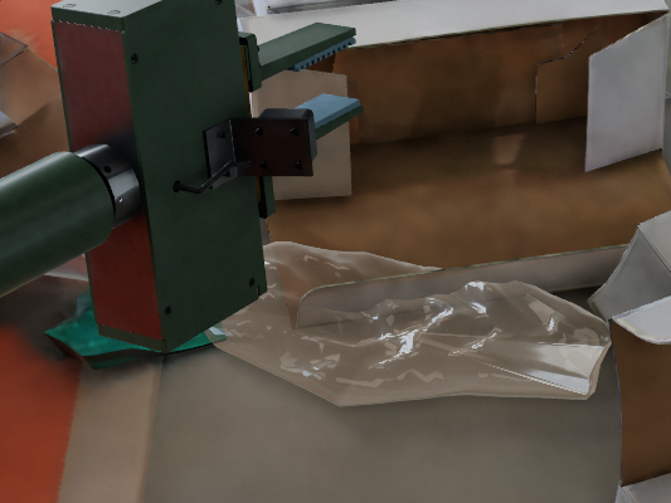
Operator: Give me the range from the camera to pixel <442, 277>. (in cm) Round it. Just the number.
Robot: 114
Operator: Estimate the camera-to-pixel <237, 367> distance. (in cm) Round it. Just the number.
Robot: 113
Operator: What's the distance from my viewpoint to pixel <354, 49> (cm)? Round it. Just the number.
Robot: 120
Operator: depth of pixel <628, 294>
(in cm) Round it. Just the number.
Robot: 110
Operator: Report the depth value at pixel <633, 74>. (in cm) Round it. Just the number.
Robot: 120
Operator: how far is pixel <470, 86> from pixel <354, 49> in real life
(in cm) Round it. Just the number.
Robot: 7
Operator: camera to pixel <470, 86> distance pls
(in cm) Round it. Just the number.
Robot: 123
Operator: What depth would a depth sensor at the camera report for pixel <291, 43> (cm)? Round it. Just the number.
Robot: 107
